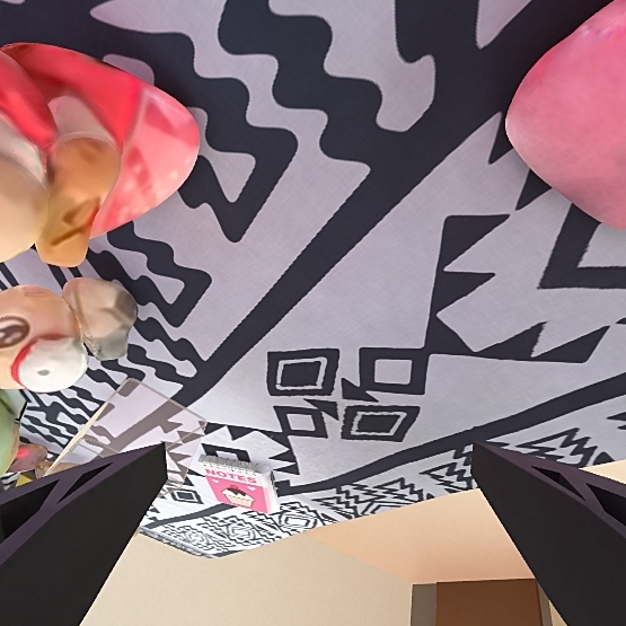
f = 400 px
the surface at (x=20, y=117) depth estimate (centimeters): 11.8
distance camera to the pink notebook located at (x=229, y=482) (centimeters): 46.5
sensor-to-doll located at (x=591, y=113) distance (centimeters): 11.6
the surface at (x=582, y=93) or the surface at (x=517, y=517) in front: surface at (x=517, y=517)
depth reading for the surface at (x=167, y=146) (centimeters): 16.8
